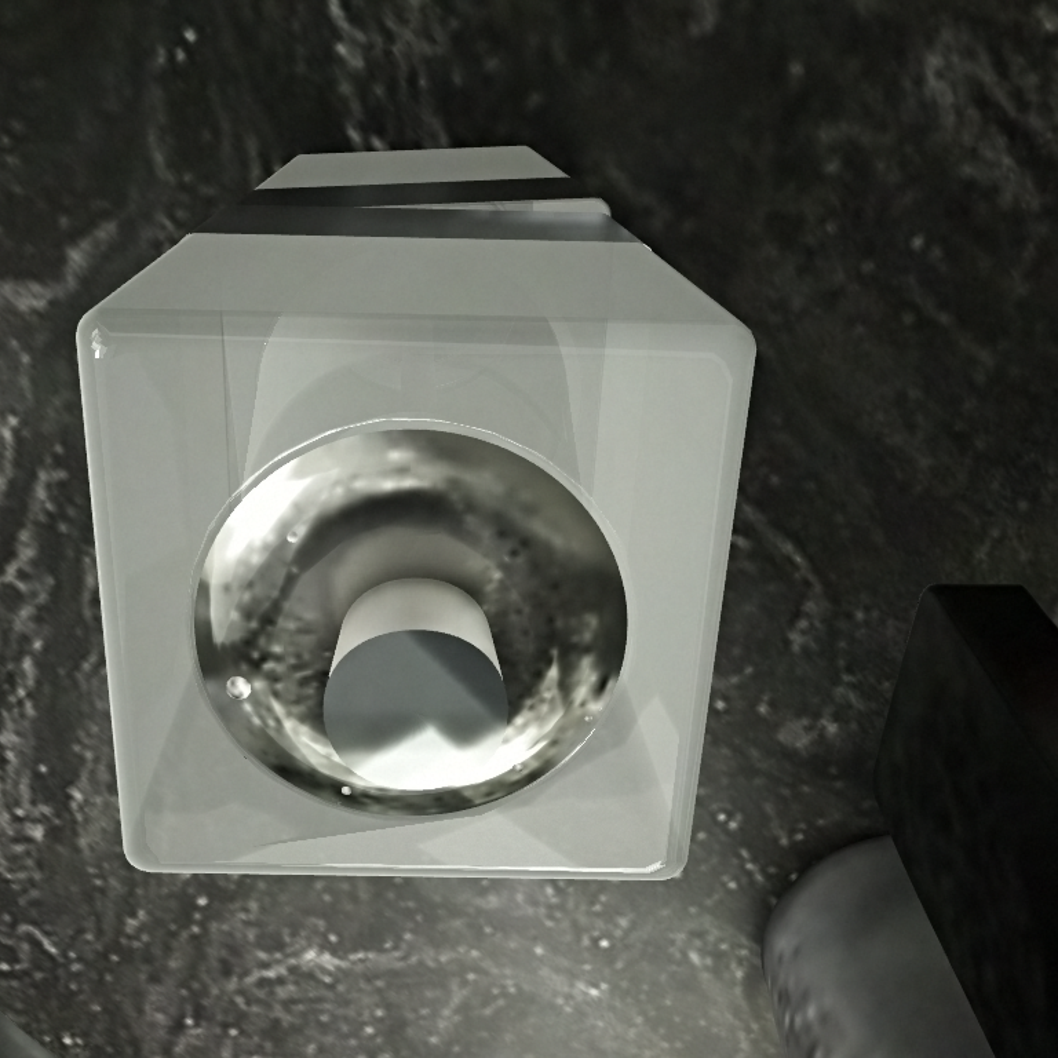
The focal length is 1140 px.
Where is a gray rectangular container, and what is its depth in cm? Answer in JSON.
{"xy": [489, 390], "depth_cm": 7.5}
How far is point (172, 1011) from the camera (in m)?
0.29
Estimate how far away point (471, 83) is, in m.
0.21
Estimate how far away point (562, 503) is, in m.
0.08
